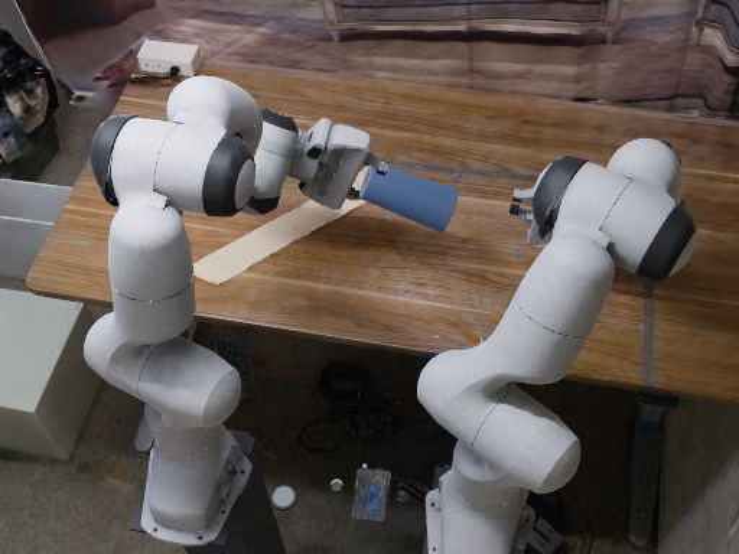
The white power outlet box seen at <179, 62> appears at a camera distance of 2.18 m.
The depth of point <169, 486> is 1.50 m.
Relative to point <217, 458>, the beige cloth strip seen at <218, 263> is further back by 0.36 m.
In this photo, of point <82, 398> and point <31, 20>, the more distant one is point <82, 398>.
The camera depth at the blue cup seen at <401, 189> is 1.65 m.
Point <583, 245> sits 1.13 m from the camera.
Along the camera's viewing axis, point <654, 271> is 1.15 m out.
